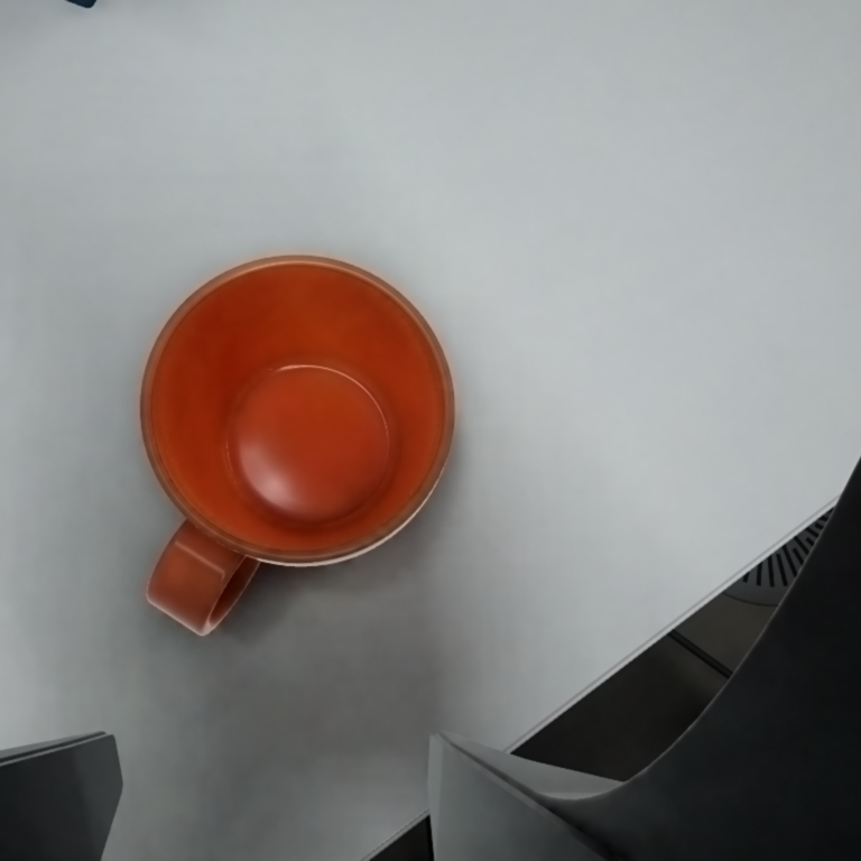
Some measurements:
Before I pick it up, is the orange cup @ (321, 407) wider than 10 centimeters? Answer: No.
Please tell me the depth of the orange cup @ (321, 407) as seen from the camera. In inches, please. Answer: About 7.4 inches from the camera.
